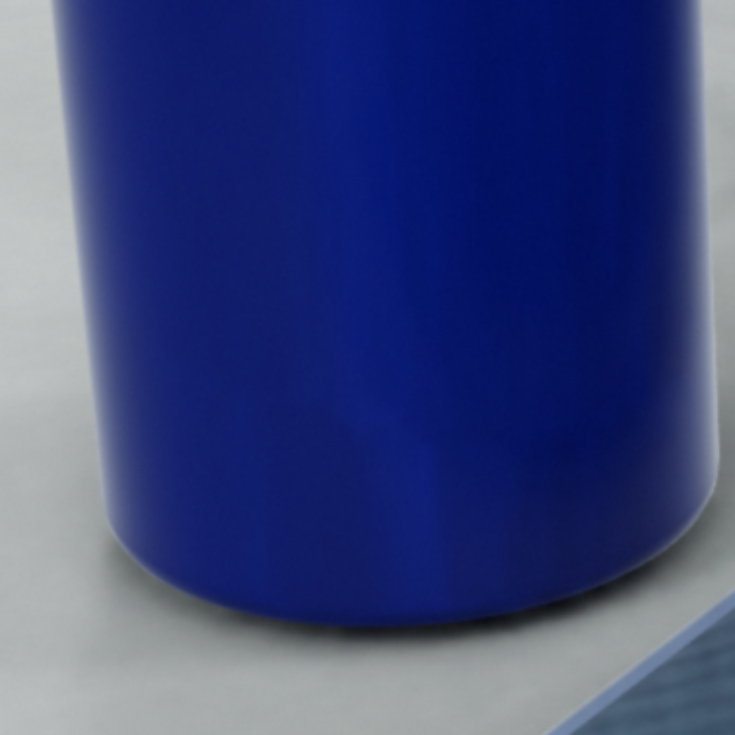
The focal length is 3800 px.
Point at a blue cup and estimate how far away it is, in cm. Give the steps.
Position in the image: (492, 189)
Endpoints: (66, 161), (707, 145)
Span in pixels = sqrt((707 - 66)^2 + (161 - 145)^2) = 641 px
Physical span ≈ 6.9 cm
Depth = focal length * physical span / span in pixels = 3800 * 6.9 / 641 = 40.9 cm
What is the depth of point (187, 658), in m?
0.412
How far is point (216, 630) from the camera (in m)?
0.417
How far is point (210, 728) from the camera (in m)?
0.398
